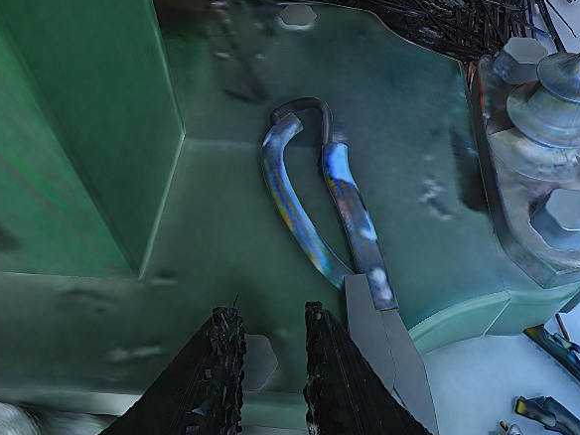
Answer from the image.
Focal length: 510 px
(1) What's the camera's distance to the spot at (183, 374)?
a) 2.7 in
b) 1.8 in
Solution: a
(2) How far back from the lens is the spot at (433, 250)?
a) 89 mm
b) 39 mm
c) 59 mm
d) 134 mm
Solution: d
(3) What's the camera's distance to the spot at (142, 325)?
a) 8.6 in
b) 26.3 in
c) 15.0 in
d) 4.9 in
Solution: d
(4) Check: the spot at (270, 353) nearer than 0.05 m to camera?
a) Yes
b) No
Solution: b
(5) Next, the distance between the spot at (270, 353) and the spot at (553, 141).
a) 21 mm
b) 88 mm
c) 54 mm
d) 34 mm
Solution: b
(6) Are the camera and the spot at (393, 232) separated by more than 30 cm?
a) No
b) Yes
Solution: a
